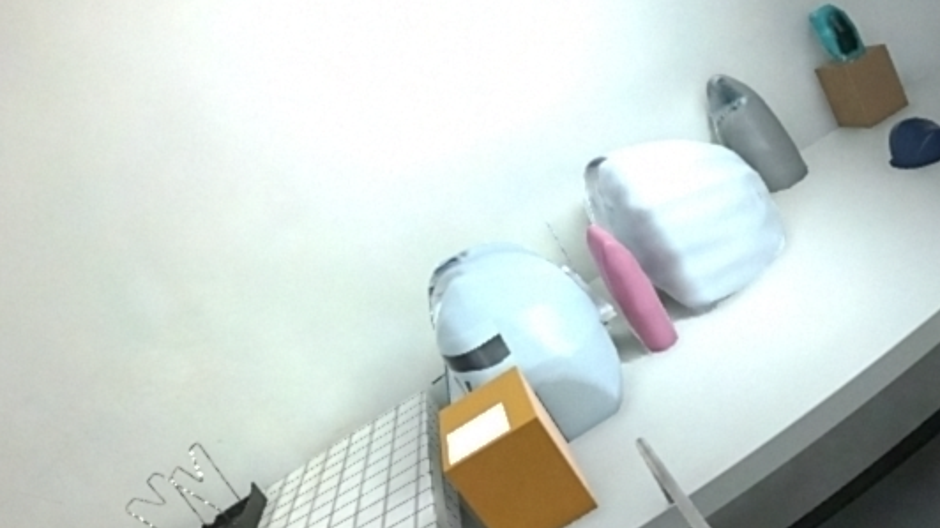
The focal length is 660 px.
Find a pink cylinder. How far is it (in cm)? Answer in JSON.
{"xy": [626, 294], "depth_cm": 72.4}
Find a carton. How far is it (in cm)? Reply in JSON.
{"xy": [879, 99], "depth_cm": 99.6}
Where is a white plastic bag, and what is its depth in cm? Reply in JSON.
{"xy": [716, 235], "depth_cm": 75.3}
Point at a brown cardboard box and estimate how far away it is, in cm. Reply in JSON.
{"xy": [488, 461], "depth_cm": 51.4}
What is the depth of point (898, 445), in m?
1.331
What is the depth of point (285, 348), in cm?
99.0
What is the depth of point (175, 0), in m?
0.813
